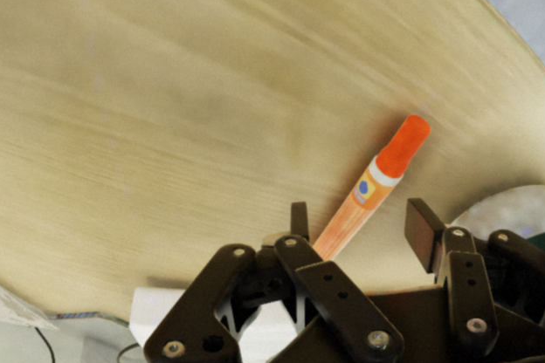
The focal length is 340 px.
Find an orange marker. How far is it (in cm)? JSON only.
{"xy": [334, 236], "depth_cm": 19.0}
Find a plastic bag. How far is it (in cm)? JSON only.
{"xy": [21, 311], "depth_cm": 32.8}
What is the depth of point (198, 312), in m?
0.084
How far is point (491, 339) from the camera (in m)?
0.066
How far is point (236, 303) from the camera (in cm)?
11.8
